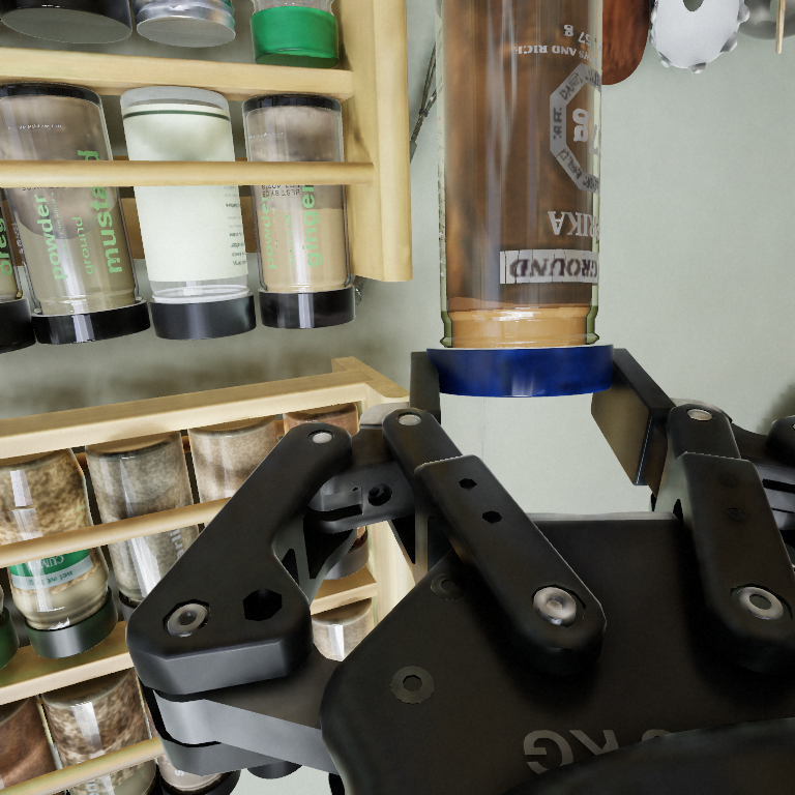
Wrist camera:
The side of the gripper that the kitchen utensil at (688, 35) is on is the right.
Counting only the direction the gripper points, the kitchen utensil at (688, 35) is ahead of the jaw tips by 30.8 cm.
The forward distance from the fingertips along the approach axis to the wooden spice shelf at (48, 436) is 7.7 cm.
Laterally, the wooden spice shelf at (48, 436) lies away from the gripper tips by 19.7 cm left.
